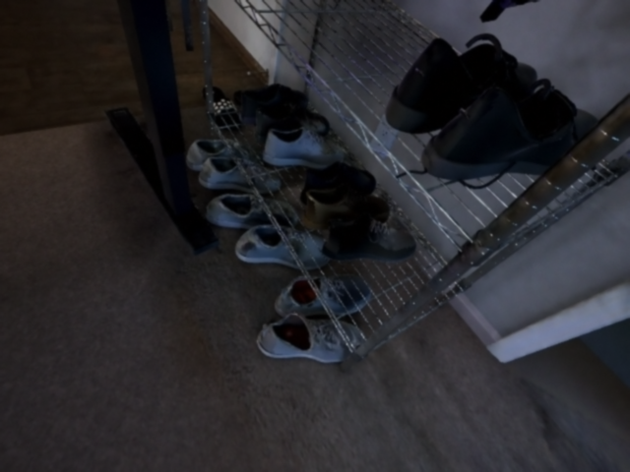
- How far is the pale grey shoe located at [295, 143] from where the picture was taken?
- ~0.932 m
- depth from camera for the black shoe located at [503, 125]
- ~0.343 m
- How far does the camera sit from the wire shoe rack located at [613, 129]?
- ~0.223 m
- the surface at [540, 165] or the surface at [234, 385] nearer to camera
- The surface at [540, 165]
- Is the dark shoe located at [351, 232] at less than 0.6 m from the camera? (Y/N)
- N
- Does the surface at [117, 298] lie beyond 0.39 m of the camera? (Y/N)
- Y
